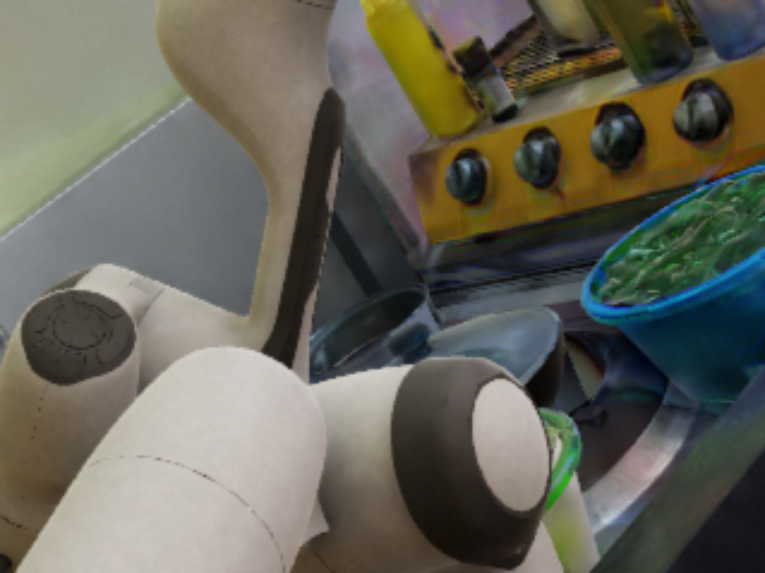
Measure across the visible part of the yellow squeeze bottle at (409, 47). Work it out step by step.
Physical span ≈ 6.2 cm
Edge pixels: (386, 61), (435, 32)
Apparent span = sqrt((435 - 386)^2 + (61 - 32)^2) = 57 px
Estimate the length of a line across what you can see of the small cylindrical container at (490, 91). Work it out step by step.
Physical span ≈ 9.8 cm
Edge pixels: (463, 41), (507, 121)
Apparent span = sqrt((507 - 463)^2 + (121 - 41)^2) = 91 px
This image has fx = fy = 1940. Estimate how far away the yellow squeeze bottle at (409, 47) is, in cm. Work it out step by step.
Distance from the camera = focal length * physical span / apparent span = 1940 * 6.2 / 57 = 211.0 cm
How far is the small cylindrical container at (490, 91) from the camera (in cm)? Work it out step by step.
Distance from the camera = focal length * physical span / apparent span = 1940 * 9.8 / 91 = 208.9 cm
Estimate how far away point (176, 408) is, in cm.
90.6
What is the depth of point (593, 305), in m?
1.66
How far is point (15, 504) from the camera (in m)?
1.20
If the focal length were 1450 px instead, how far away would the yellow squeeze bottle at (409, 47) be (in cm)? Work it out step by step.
Distance from the camera = focal length * physical span / apparent span = 1450 * 6.2 / 57 = 157.7 cm
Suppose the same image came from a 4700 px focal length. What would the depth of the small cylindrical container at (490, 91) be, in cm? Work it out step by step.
Distance from the camera = focal length * physical span / apparent span = 4700 * 9.8 / 91 = 506.2 cm
